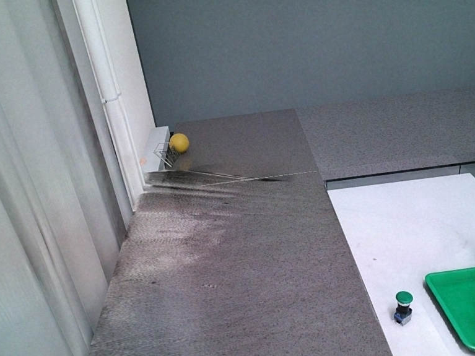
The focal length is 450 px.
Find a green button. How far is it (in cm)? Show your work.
Position in the image: (402, 299)
Edges: (401, 323), (406, 291)
Span in the image = sqrt((406 - 401)**2 + (323 - 291)**2) = 32 px
Real span ~ 7.7 cm
Distance from the camera = focal length * real span / span in the image = 450 * 7.7 / 32 = 108.3 cm
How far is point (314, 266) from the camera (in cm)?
111.7
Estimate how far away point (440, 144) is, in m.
1.59
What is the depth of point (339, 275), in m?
1.08
